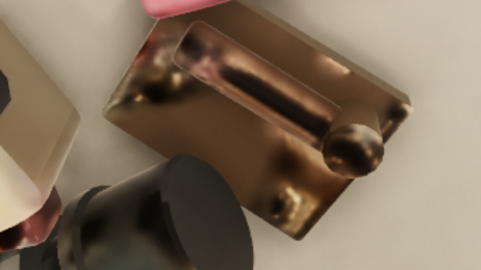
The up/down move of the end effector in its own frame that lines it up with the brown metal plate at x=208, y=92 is 34 mm down.
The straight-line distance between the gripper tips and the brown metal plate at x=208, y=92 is 59 mm.
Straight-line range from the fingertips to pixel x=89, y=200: 73 mm.
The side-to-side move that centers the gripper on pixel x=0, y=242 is 46 mm left.
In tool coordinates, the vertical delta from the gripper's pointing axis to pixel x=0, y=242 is 52 mm down.
